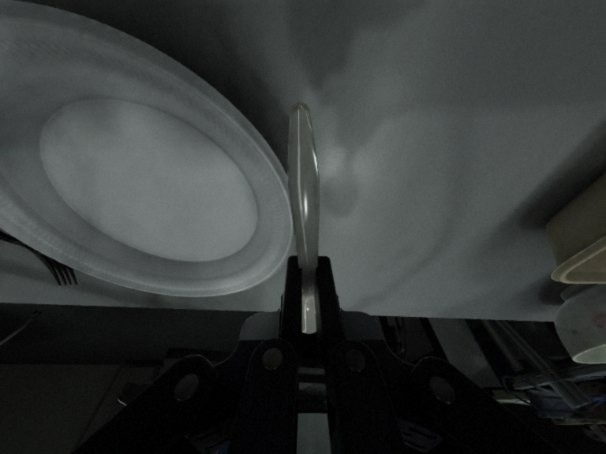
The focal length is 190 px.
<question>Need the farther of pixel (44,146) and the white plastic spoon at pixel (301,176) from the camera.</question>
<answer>Pixel (44,146) is further.</answer>
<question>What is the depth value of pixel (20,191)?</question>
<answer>Around 5.5 inches.</answer>
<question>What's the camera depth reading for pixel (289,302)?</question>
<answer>2.6 inches from the camera.</answer>
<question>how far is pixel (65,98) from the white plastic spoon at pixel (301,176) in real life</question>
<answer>Close to 6.2 inches.</answer>
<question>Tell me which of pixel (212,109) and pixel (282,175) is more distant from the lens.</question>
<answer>Pixel (282,175) is more distant.</answer>
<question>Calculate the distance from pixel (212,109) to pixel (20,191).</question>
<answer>roughly 6.6 inches</answer>
